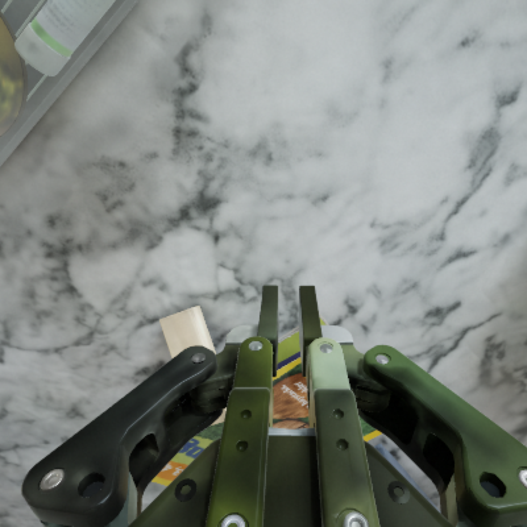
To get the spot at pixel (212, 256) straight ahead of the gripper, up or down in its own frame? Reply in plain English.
To aim directly at the spot at pixel (212, 256), the end effector must shift, in its own frame, down.

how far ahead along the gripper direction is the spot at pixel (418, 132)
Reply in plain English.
The axial distance from the jaws to the spot at pixel (418, 132) is 79 mm.

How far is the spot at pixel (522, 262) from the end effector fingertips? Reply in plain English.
The Euclidean distance from the gripper fingertips to the spot at pixel (522, 262) is 179 mm.

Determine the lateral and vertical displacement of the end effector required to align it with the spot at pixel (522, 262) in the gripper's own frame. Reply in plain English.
In the gripper frame, pointing the fingers straight at the spot at pixel (522, 262) calls for a shift of 161 mm right and 21 mm down.

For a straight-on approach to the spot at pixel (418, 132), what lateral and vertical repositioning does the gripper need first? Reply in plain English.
Lining up the fingers on the spot at pixel (418, 132) means moving them 75 mm right and 63 mm up.

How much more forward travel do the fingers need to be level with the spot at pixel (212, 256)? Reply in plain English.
Measured along the approach axis, the fingertips are short of the spot at pixel (212, 256) by 69 mm.

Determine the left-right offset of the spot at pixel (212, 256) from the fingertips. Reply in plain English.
To be in line with the spot at pixel (212, 256), the fingertips should slide 49 mm left.

